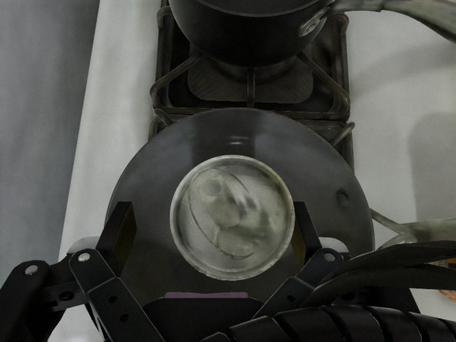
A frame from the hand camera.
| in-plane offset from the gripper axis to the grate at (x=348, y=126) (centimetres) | right: 12.7 / down: 1.3 |
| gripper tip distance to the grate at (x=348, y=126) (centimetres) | 18.7 |
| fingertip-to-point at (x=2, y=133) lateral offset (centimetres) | left: 18.1 |
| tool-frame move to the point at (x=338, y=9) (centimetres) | right: 9.6 / up: 9.0 / forward: 12.8 |
